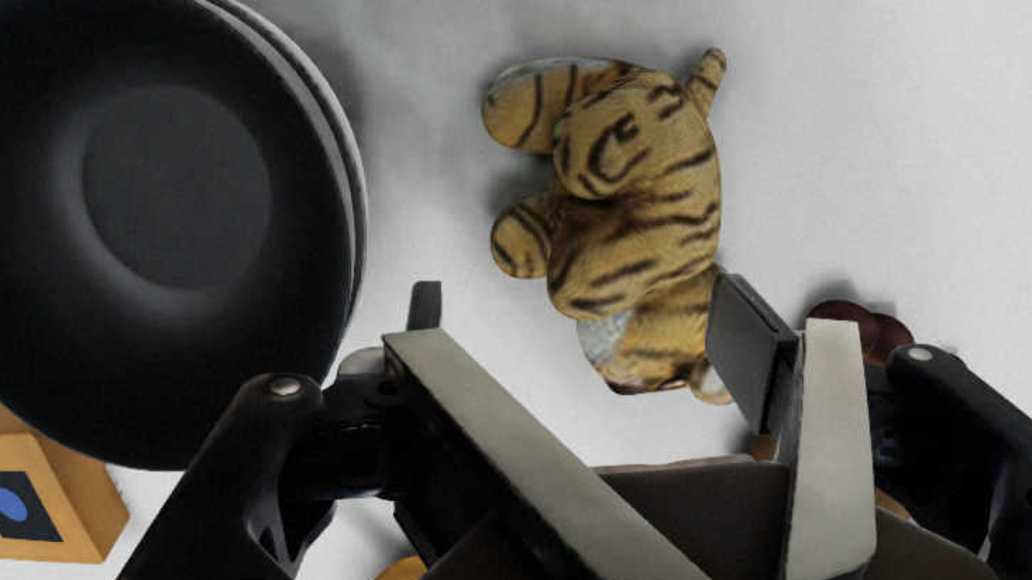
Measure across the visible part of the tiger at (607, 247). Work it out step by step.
Real size ~ 12.5 cm
Endpoints: (603, 57), (610, 387)
Size in pixels = sqrt((610 - 603)**2 + (387 - 57)**2) = 330 px
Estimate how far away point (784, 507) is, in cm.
8.6
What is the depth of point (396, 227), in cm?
29.9
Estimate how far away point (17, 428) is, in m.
0.310
